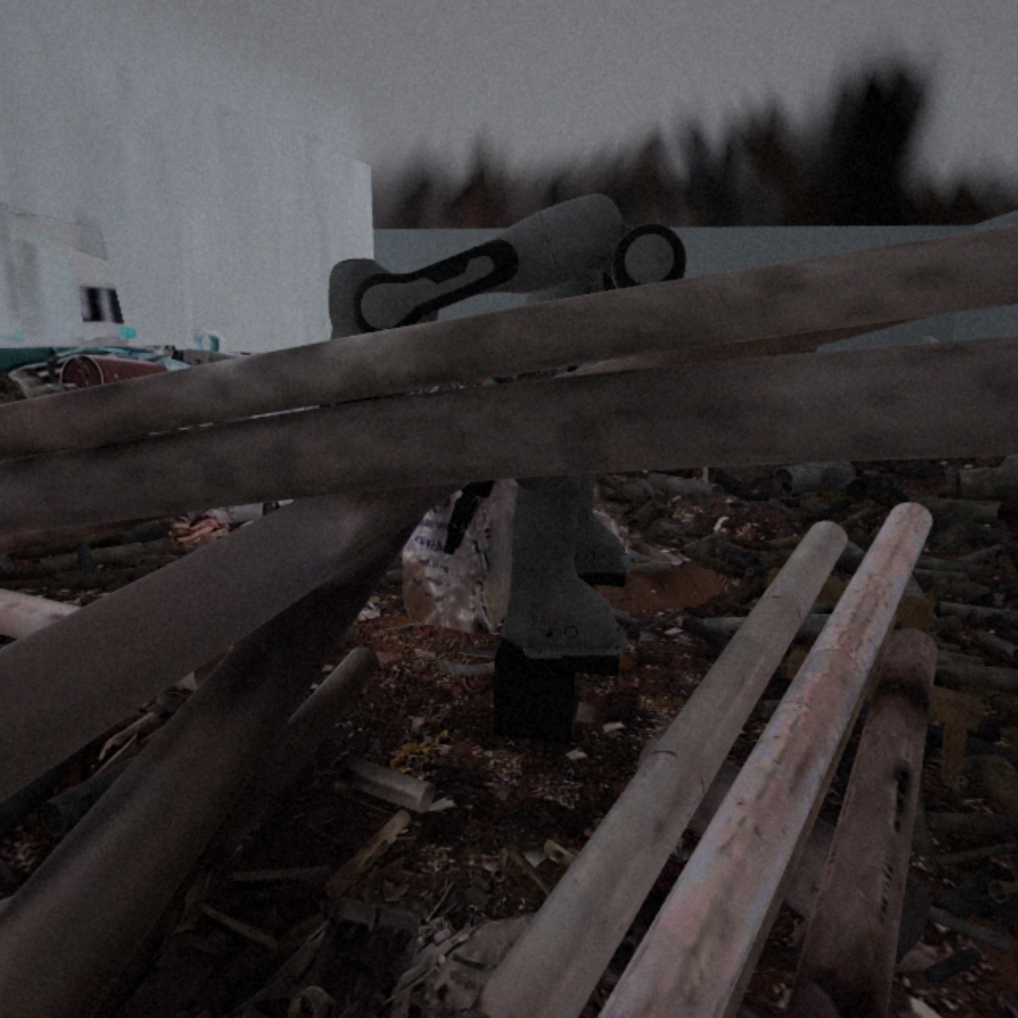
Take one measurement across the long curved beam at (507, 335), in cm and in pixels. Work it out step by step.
True size ~ 7.2 cm
Edge pixels: (503, 308), (514, 373)
Size in pixels = sqrt((514 - 503)**2 + (373 - 308)**2) = 66 px
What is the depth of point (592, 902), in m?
0.60
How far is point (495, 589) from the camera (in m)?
1.55
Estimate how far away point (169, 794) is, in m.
0.65
